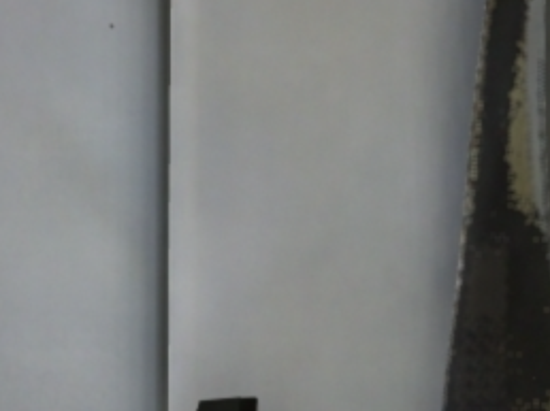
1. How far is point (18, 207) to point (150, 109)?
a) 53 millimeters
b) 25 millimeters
b
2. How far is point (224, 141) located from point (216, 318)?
25 millimeters.
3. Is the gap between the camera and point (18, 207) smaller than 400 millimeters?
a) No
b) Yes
b
